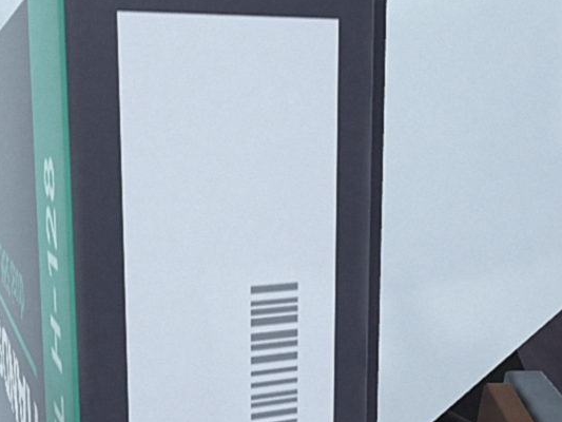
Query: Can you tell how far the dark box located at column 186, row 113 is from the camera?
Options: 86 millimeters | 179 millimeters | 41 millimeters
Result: 86 millimeters
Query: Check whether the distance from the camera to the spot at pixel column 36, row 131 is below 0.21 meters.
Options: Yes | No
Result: Yes
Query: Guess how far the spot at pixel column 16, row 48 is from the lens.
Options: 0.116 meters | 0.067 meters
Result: 0.116 meters
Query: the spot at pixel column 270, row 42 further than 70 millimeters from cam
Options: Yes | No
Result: Yes
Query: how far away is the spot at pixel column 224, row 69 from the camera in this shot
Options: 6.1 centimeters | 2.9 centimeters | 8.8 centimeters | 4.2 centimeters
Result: 8.8 centimeters
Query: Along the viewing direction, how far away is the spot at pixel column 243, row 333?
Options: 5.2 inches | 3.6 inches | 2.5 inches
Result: 3.6 inches
